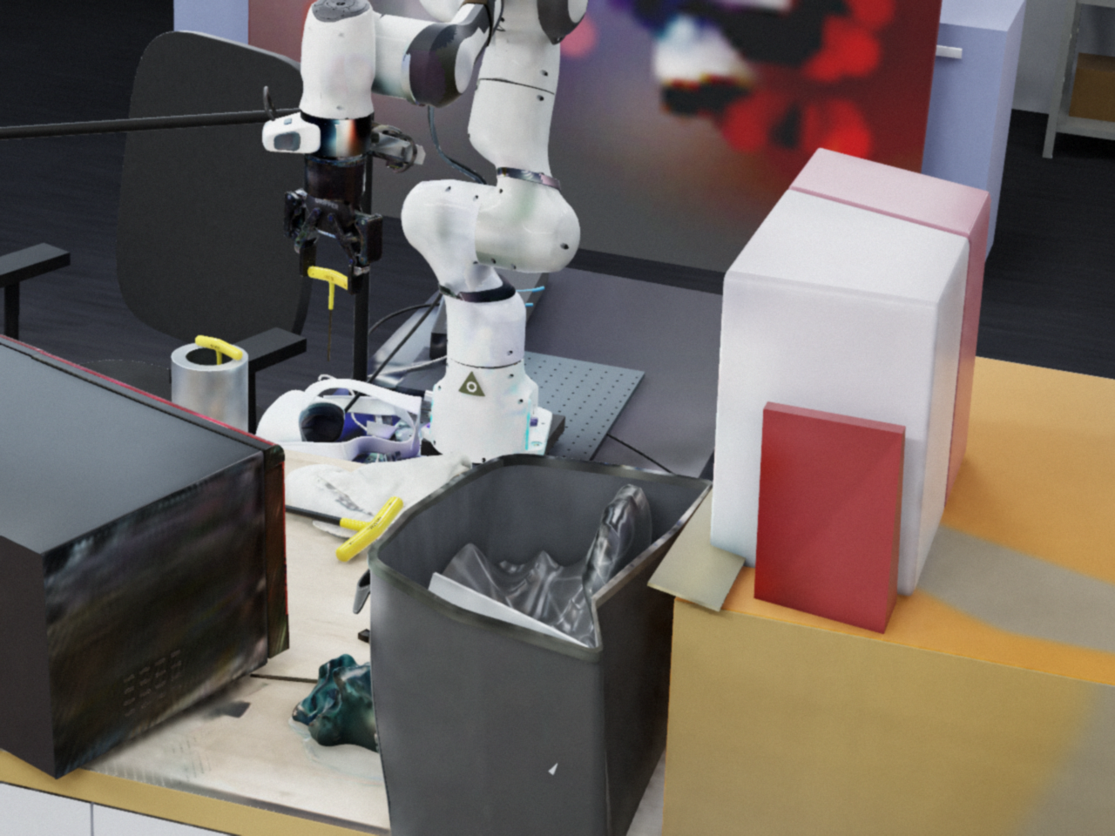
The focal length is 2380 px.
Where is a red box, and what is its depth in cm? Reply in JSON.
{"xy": [836, 470], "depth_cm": 215.1}
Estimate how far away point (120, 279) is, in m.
4.439
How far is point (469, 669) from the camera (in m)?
2.247
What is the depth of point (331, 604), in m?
2.842
